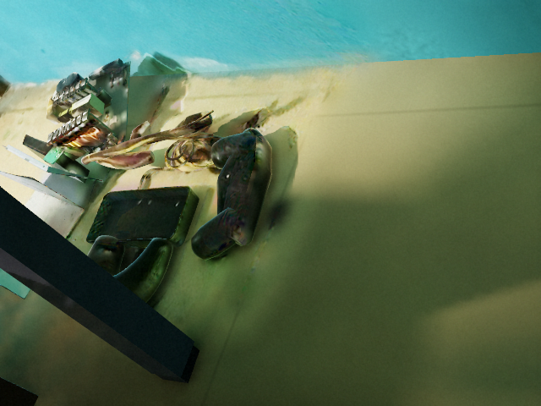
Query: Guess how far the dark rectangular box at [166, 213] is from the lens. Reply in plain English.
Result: It's 97.6 cm away.
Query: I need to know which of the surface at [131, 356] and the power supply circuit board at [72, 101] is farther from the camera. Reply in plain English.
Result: My answer is the power supply circuit board at [72, 101].
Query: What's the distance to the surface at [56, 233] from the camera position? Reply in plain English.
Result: Depth: 67.0 cm.
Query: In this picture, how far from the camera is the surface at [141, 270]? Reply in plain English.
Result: Estimated at 89.7 cm.
